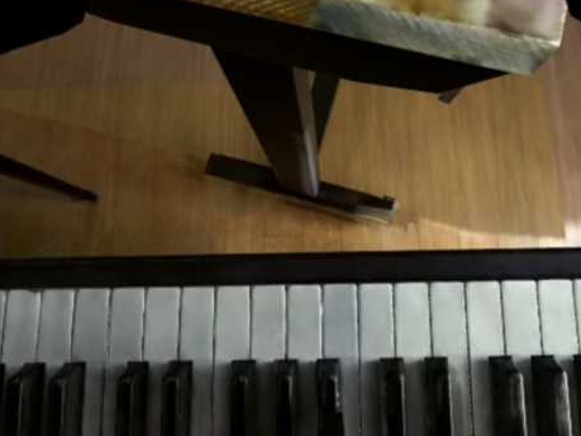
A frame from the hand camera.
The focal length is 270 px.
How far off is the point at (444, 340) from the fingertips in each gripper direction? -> Right by 74mm / up by 49mm / forward by 12mm
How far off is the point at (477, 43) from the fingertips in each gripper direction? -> Right by 122mm / up by 282mm / forward by 28mm
